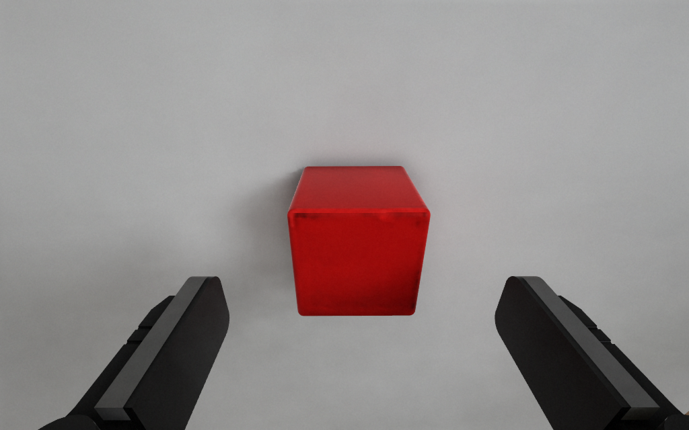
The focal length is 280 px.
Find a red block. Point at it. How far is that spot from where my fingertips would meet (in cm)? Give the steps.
Where the fingertips would meet: at (362, 284), depth: about 9.2 cm
Red block: at (358, 250), depth: about 9.6 cm
Ahead = object depth - fingertip depth = 9.6 - 9.2 = 0.4 cm
Right of the fingertips: about -0.1 cm
Down from the fingertips: about -1.1 cm
Distance = sqrt(ahead^2 + right^2 + down^2) = sqrt(0.4^2 + (-0.1)^2 + (-1.1)^2) = 1.2 cm
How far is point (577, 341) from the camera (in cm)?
6.1
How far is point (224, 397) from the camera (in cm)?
21.8
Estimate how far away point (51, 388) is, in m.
0.212
